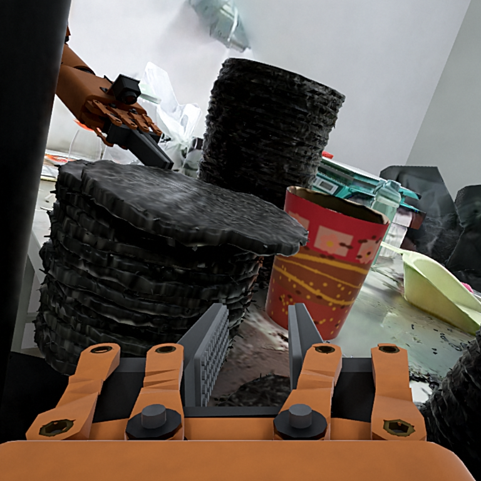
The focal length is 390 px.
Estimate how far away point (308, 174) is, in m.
0.661
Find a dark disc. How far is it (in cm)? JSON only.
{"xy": [138, 252], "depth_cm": 31.1}
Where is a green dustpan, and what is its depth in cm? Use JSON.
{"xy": [436, 281], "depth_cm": 101.5}
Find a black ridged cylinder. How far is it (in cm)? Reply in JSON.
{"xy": [217, 223], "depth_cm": 28.9}
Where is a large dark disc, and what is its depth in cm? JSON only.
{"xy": [96, 227], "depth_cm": 31.2}
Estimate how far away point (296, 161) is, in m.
0.623
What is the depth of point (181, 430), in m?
0.076
